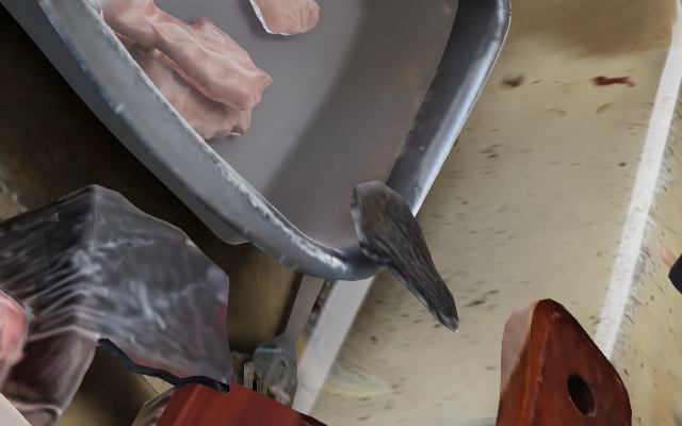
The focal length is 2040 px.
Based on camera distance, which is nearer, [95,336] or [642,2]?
[95,336]

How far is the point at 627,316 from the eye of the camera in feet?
2.610

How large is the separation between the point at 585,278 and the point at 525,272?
1.09 inches

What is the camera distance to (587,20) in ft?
3.207

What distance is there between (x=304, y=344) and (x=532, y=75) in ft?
0.763

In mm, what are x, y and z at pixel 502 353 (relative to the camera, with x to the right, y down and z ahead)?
(55, 47, 689)

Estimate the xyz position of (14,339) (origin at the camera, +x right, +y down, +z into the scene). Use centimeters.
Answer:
(-8.0, 3.1, 49.8)

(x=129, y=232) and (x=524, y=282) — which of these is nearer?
(x=129, y=232)

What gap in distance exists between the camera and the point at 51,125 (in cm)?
74.3

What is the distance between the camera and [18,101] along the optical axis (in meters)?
0.734

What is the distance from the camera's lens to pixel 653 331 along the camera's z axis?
2.649 feet

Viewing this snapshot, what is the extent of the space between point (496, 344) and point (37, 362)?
321 mm

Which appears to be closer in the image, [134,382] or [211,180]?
[134,382]

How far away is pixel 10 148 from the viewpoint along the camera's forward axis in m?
0.720

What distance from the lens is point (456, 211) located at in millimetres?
888

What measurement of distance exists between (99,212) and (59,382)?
57 millimetres

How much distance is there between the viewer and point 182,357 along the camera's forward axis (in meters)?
0.534
